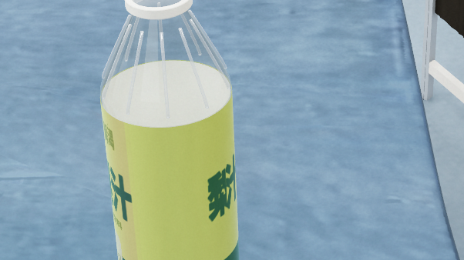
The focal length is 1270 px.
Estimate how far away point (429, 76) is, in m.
2.244
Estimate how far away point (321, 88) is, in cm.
88.3
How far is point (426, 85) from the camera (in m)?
2.255
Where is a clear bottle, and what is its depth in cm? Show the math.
Position in the image: (168, 225)
Edge pixels: (106, 155), (234, 150)
Size in pixels = √((234 - 106)² + (155 - 150)²) = 128 px
Physical size ≈ 6.2 cm
Distance = focal length × physical size / size in pixels = 1270 × 6.2 / 128 = 61.5 cm
